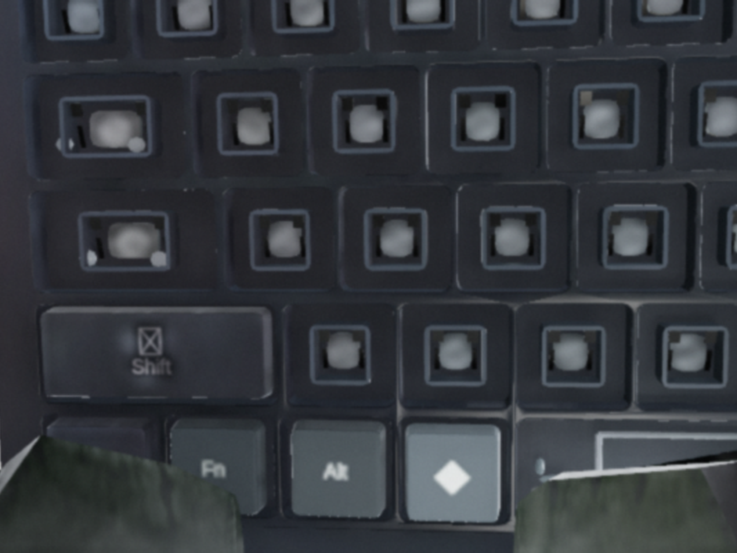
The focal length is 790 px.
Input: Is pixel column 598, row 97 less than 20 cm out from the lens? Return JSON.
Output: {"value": true}
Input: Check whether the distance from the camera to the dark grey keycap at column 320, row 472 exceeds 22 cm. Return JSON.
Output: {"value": false}
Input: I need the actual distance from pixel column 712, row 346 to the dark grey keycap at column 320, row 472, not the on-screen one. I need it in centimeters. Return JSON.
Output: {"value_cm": 6.8}
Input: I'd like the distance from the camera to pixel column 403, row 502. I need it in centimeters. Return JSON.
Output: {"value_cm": 13.7}
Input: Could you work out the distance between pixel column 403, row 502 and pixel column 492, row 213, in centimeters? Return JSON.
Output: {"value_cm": 5.2}
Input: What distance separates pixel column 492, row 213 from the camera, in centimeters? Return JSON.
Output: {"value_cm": 12.7}
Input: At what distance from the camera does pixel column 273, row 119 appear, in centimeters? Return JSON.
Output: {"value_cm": 13.3}
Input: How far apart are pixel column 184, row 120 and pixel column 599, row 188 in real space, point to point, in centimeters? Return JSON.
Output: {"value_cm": 6.9}
